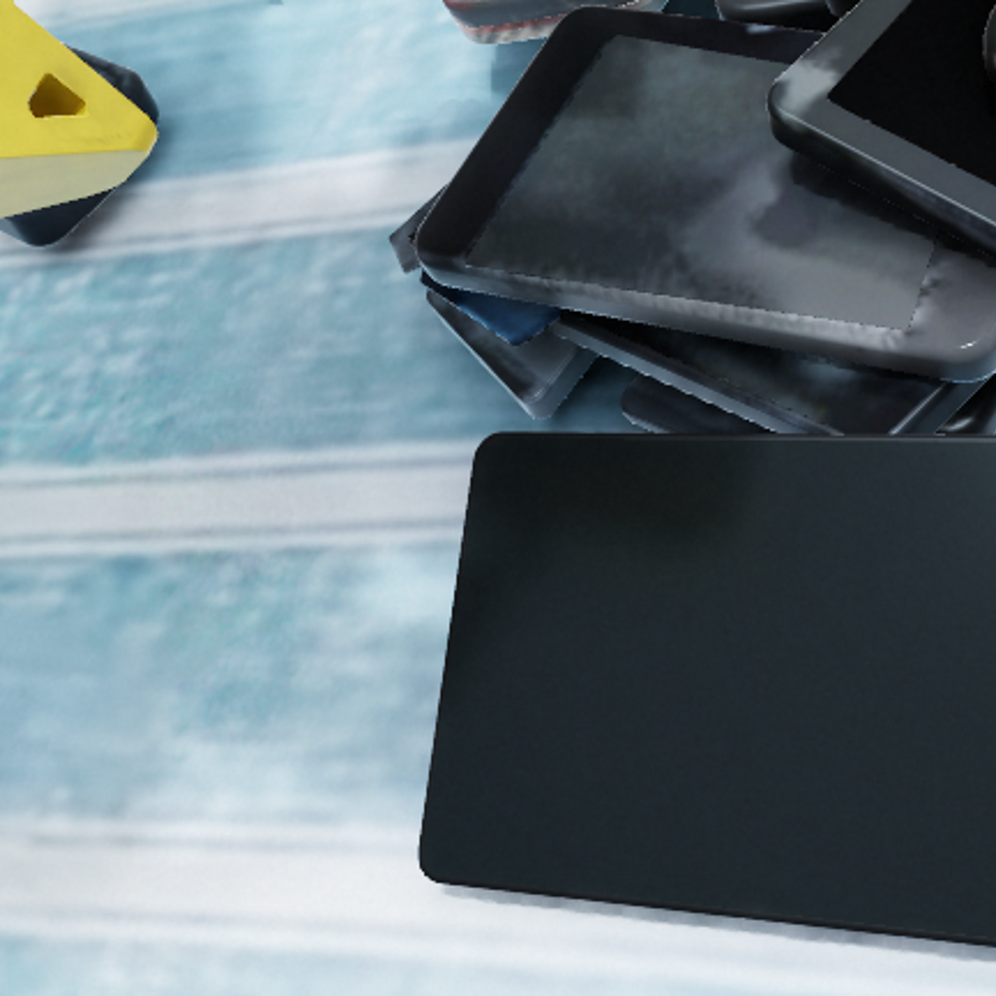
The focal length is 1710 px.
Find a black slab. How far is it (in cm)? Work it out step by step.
Pixel: (812, 649)
Opposite edges: (848, 930), (875, 433)
Apparent size = √((875 - 848)² + (930 - 433)²) = 498 px
Physical size ≈ 7.3 cm
Depth = focal length × physical size / apparent size = 1710 × 7.3 / 498 = 25.1 cm
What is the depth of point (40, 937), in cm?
29.6
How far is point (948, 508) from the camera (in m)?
0.253
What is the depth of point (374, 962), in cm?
27.4
